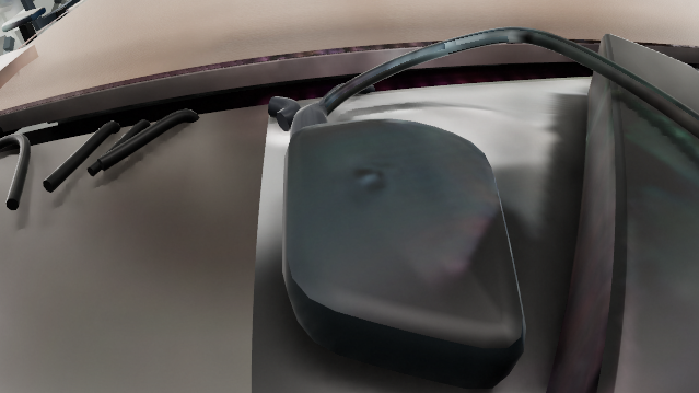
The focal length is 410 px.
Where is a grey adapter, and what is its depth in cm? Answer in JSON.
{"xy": [452, 309], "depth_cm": 7.9}
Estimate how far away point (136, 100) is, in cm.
19.7
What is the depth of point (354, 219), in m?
0.100
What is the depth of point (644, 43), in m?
0.219
